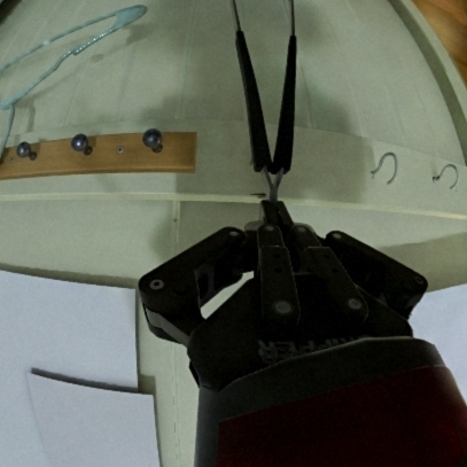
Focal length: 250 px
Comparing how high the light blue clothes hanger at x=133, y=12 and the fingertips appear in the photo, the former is higher.
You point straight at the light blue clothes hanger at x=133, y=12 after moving 154 millimeters to the left and 209 millimeters up.
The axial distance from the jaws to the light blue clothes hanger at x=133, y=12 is 196 millimeters.
